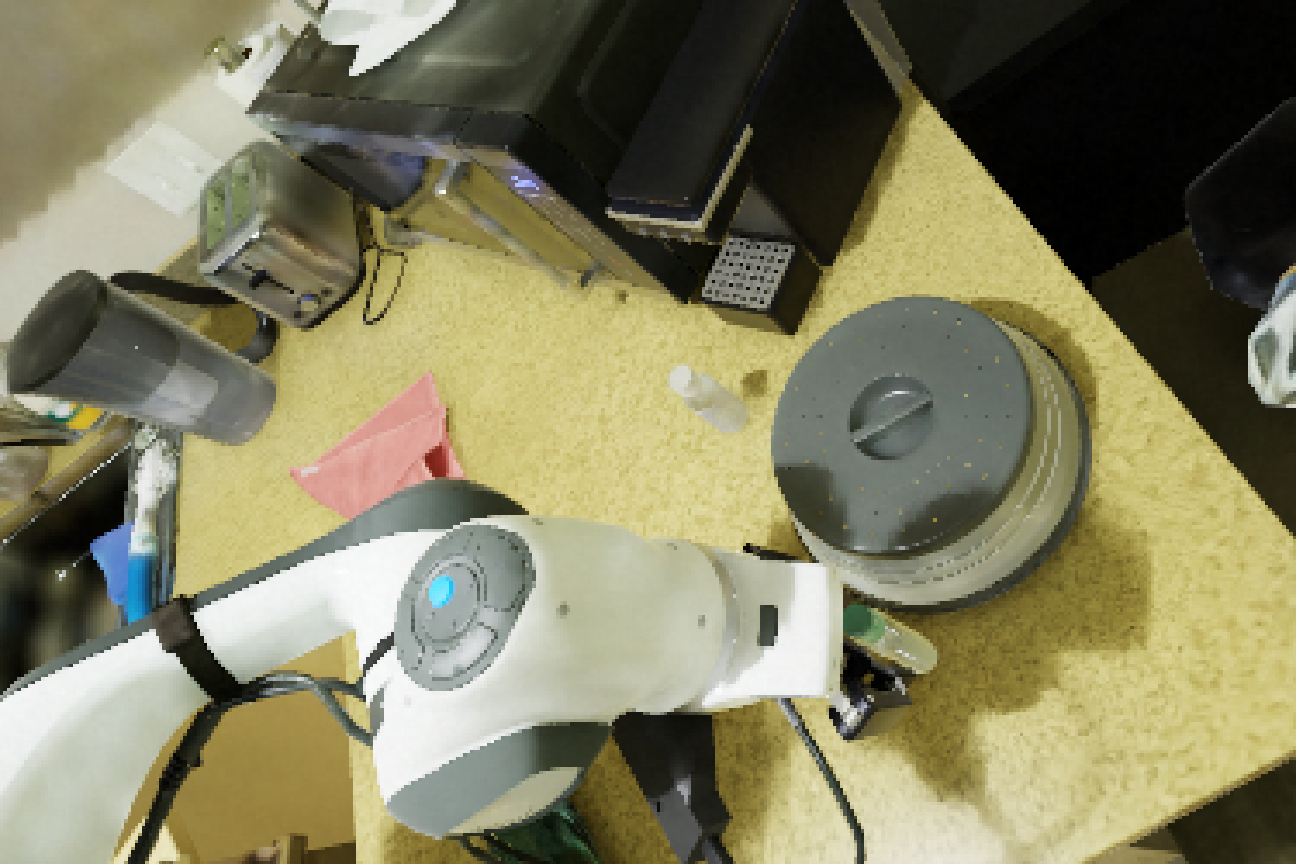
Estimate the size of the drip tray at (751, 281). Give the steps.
Real size: about 10.2 cm
Opposite edges: (715, 263), (810, 304)
Size in pixels = sqrt((810 - 715)^2 + (304 - 263)^2) = 103 px
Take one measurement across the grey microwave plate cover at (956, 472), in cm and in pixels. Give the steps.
Real size: about 24.8 cm
Opposite edges: (784, 386), (1070, 529)
Size in pixels = sqrt((1070 - 784)^2 + (529 - 386)^2) = 320 px
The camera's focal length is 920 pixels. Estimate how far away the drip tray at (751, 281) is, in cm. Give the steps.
Depth = focal length * real size / size in pixels = 920 * 10.2 / 103 = 91.1 cm
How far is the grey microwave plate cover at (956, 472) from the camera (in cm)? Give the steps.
Depth = focal length * real size / size in pixels = 920 * 24.8 / 320 = 71.3 cm
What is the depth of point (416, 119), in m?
0.837
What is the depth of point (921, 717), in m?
0.676
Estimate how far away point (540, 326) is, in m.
1.084
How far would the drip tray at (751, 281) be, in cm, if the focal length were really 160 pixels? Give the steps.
Depth = focal length * real size / size in pixels = 160 * 10.2 / 103 = 15.8 cm
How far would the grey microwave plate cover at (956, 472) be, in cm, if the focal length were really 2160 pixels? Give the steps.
Depth = focal length * real size / size in pixels = 2160 * 24.8 / 320 = 167.4 cm
